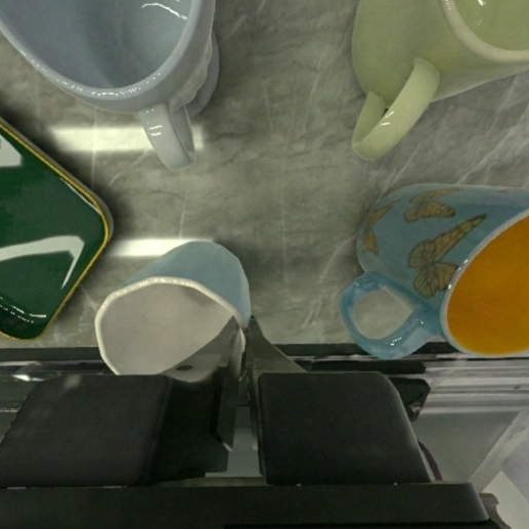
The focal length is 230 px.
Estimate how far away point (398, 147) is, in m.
0.18
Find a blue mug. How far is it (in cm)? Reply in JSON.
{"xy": [501, 259], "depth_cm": 16.3}
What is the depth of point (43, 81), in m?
0.17
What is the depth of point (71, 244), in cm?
21.3
